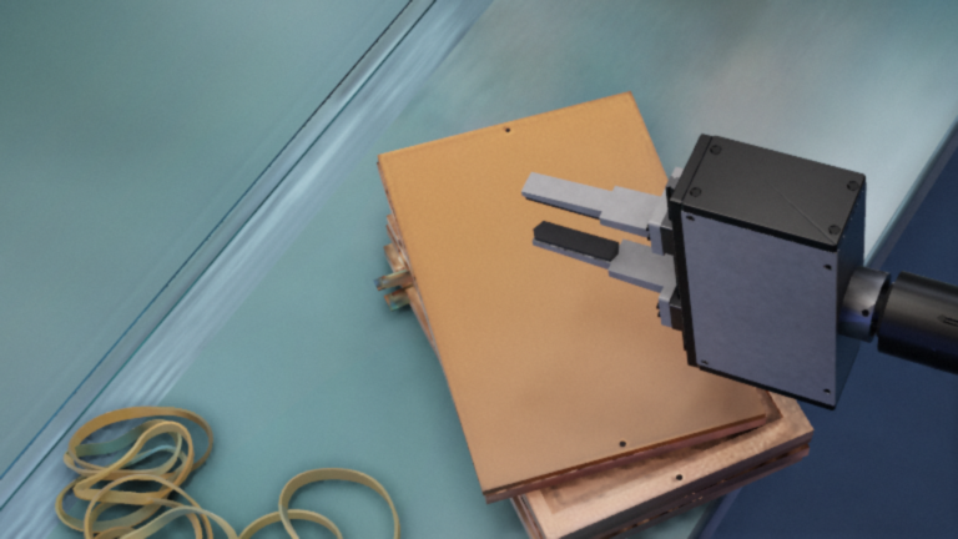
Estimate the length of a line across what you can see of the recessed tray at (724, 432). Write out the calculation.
True span: about 16.9 cm
Edge pixels: (485, 500), (765, 419)
Span in the image = sqrt((765 - 485)^2 + (500 - 419)^2) = 291 px
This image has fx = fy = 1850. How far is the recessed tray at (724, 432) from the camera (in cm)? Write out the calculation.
Distance from the camera = focal length * true span / span in the image = 1850 * 16.9 / 291 = 107.4 cm
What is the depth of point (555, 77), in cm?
127.7
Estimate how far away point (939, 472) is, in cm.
193.6
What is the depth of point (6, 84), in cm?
130.4
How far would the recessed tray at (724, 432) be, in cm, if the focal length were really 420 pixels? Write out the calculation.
Distance from the camera = focal length * true span / span in the image = 420 * 16.9 / 291 = 24.4 cm
